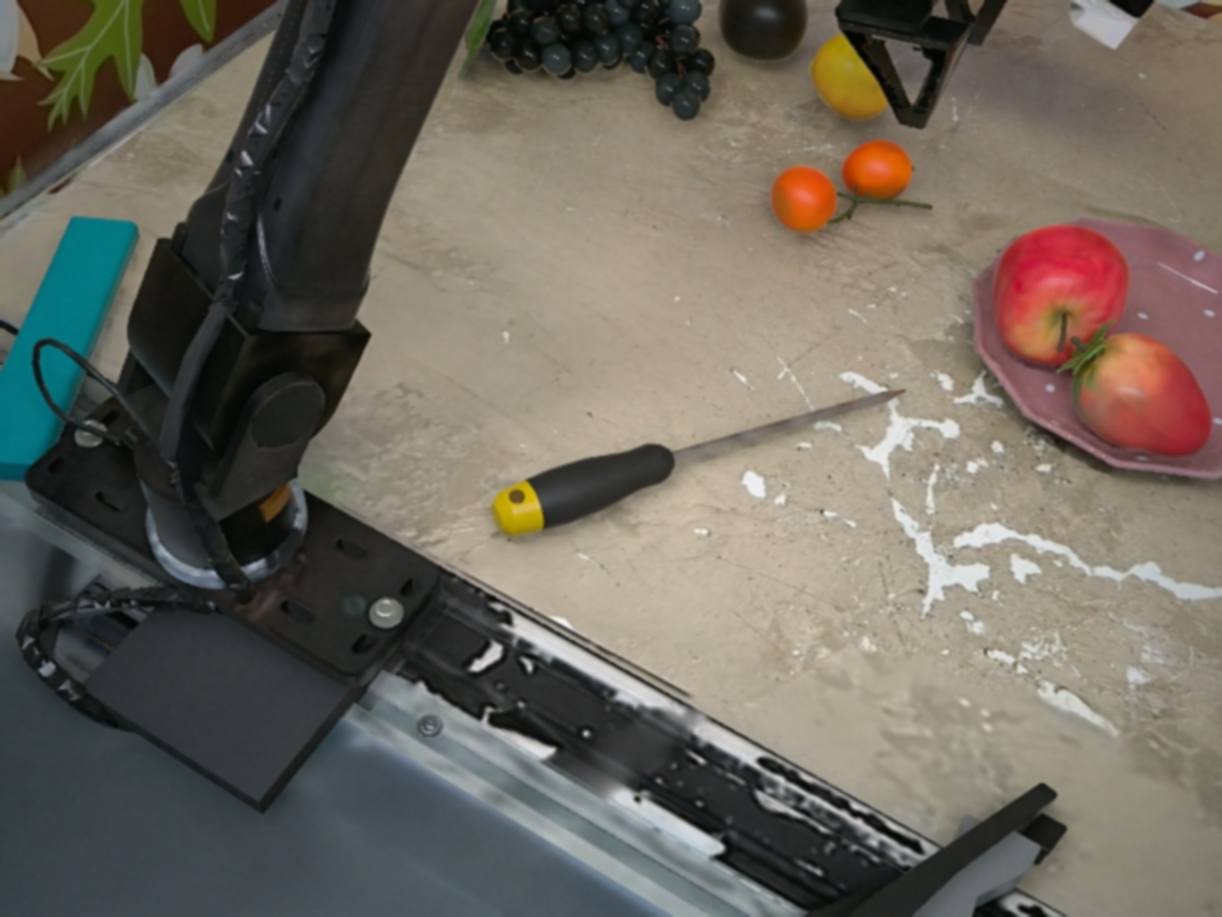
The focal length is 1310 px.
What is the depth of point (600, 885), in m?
0.546
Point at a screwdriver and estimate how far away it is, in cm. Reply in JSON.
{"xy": [544, 499], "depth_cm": 63.4}
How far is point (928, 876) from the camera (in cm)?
53.1
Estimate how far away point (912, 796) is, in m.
0.583
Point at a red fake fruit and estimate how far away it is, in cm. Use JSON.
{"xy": [1138, 382], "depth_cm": 66.1}
